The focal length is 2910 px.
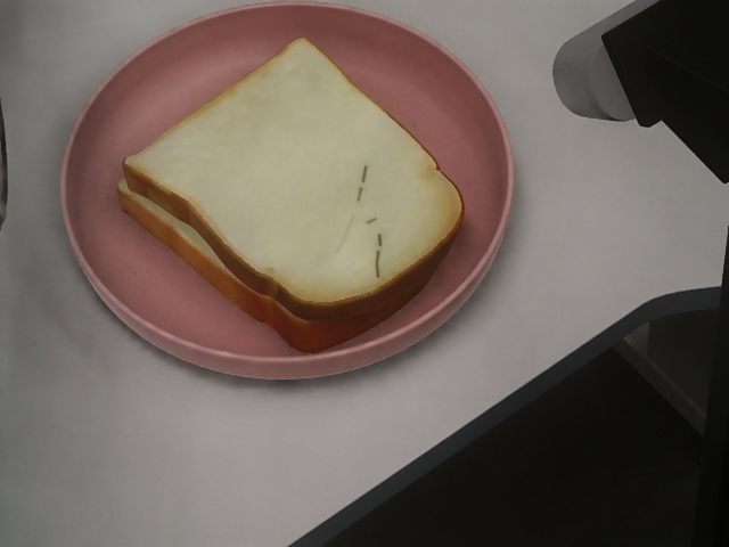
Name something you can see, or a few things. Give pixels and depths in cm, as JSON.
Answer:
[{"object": "bread slice", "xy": [332, 172], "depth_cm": 131.9}]

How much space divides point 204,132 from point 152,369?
0.368 ft

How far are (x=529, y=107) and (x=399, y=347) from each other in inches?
6.52

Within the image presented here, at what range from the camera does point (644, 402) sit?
2.172m

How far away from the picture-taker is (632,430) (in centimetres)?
215.9

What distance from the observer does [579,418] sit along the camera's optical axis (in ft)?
7.107

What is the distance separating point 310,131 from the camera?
133.3 centimetres

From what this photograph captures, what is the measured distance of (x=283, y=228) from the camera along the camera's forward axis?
1.302 m

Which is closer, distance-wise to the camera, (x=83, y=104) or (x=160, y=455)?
(x=160, y=455)

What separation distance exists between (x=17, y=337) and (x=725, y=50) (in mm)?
576

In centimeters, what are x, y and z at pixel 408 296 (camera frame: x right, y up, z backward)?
(2.0, -1.1, -132.0)

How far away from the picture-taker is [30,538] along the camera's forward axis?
1265mm

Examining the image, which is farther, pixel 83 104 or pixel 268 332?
pixel 83 104

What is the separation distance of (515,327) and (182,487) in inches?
6.65

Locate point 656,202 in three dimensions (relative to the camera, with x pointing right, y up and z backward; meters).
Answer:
(0.136, 0.033, -1.357)

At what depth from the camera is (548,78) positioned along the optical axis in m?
1.401

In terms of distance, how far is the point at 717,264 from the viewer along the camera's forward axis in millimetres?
1336
